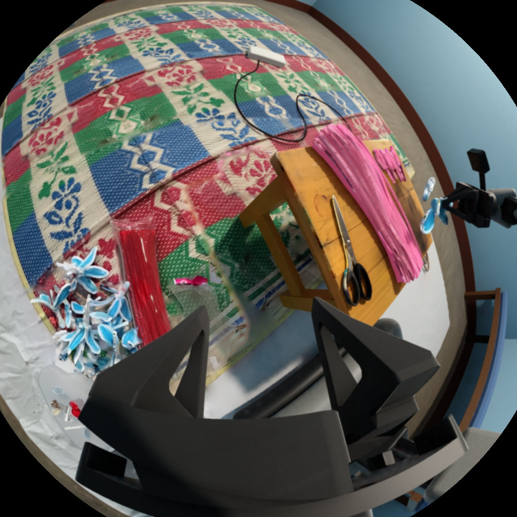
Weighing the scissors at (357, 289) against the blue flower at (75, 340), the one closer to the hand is the scissors.
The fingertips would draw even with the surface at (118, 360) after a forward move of ten centimetres.
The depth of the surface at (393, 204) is twenty-nine centimetres.
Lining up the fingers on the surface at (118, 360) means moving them twenty-seven centimetres left and twenty-four centimetres down.
